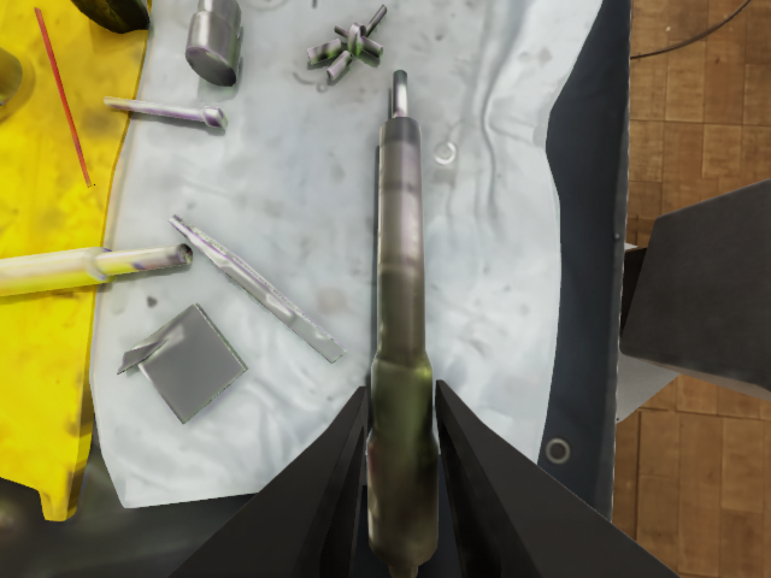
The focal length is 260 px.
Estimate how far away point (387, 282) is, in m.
0.10
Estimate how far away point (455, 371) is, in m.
0.12
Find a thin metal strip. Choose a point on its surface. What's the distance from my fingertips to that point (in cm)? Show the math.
Where the fingertips would meet: at (401, 395), depth ≈ 10.9 cm
Thin metal strip: at (313, 332), depth ≈ 11.9 cm
Forward = object depth - fingertip depth = 11.9 - 10.9 = 1.0 cm
Right of the fingertips ≈ -3.9 cm
Down from the fingertips ≈ -2.4 cm
Straight-line distance = sqrt(forward^2 + right^2 + down^2) = sqrt(1.0^2 + (-3.9)^2 + (-2.4)^2) = 4.7 cm
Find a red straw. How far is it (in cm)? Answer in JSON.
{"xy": [47, 42], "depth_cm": 13.4}
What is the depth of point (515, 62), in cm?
12.5
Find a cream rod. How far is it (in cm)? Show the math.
Pixel: (89, 259)
Edges: (92, 246), (97, 284)
Apparent span = sqrt((97 - 92)^2 + (284 - 246)^2) = 38 px
Real span ≈ 1.7 cm
Distance from the camera = focal length * real span / apparent span = 260 * 1.7 / 38 = 11.6 cm
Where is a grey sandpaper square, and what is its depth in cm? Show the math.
Pixel: (198, 375)
Edges: (153, 333), (209, 403)
Apparent span = sqrt((209 - 153)^2 + (403 - 333)^2) = 90 px
Real span ≈ 4.3 cm
Distance from the camera = focal length * real span / apparent span = 260 * 4.3 / 90 = 12.4 cm
